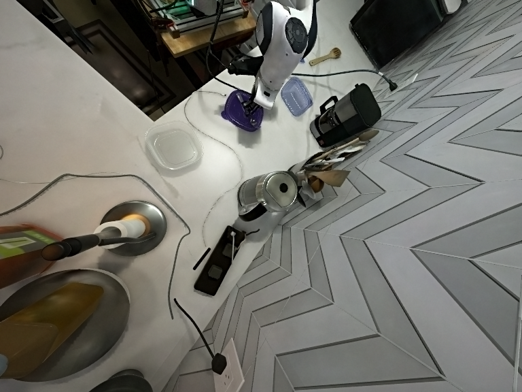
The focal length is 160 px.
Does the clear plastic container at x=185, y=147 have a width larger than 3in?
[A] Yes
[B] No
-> A
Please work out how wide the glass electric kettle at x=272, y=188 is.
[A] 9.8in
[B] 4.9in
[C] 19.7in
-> B
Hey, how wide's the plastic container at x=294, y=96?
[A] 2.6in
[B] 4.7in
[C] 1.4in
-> B
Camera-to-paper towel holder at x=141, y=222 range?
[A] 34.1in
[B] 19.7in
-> B
